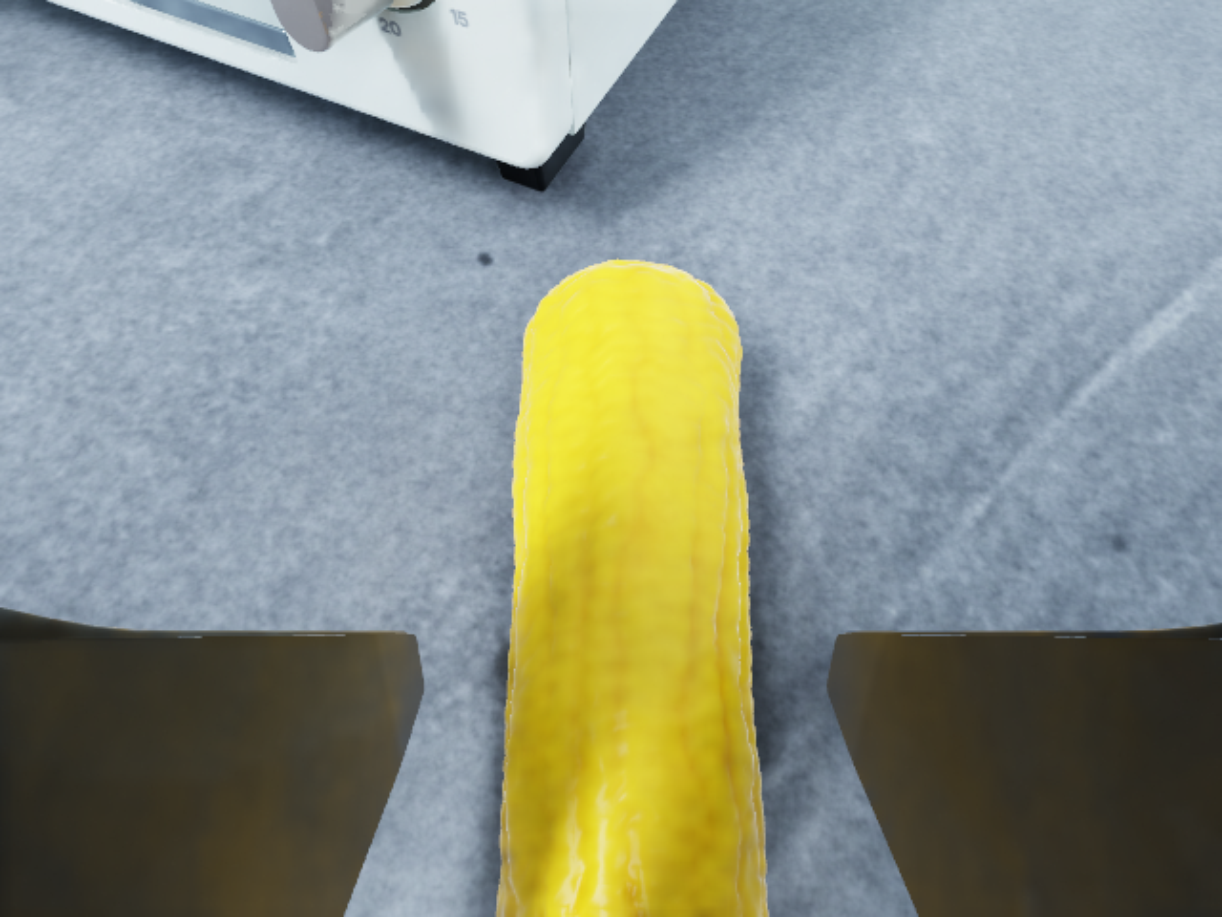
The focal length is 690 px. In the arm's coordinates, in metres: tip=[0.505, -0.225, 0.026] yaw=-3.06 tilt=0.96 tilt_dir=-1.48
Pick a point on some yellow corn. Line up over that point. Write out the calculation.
Yellow corn: pixel (621, 440)
Spot straight below the gripper: (624, 682)
Error right in the image ≈ -0.002 m
Error up in the image ≈ 0.029 m
Image right, in the arm's axes = (cos(yaw), sin(yaw)) = (cos(-3.06), sin(-3.06)) = (-0.997, -0.082)
Image up, in the arm's axes = (-sin(yaw), cos(yaw)) = (0.082, -0.997)
Move = error right × image right + error up × image up = -0.002 × (-0.997, -0.082) + 0.029 × (0.082, -0.997) = (0.004, -0.029) m
Target = tip + move = (0.505, -0.225) + (0.004, -0.029) = (0.509, -0.254) m
Length of the move = √(0.004² + (-0.029)²) = 0.029 m
Already lined up (within 0.02 m)? 0.029 ≥ 0.02, so no
